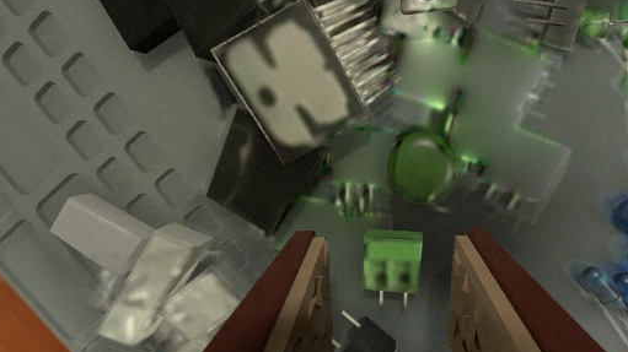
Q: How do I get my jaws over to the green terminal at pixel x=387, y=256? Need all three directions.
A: Left: 0.0cm, up: 0.2cm and forward: 1.2cm.
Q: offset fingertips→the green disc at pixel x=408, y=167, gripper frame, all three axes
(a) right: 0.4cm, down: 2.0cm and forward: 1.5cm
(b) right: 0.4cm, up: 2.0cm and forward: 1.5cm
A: b
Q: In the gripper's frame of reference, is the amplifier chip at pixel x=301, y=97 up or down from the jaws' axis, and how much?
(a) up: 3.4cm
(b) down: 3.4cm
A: a
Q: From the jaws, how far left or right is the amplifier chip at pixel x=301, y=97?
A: Left: 1.7cm.
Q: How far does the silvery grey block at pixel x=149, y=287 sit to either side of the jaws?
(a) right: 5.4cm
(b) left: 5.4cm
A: b
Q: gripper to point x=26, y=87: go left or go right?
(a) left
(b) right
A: a
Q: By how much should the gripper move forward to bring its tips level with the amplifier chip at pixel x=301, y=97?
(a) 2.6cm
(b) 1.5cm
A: b
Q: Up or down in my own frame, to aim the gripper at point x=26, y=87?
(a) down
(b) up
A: b
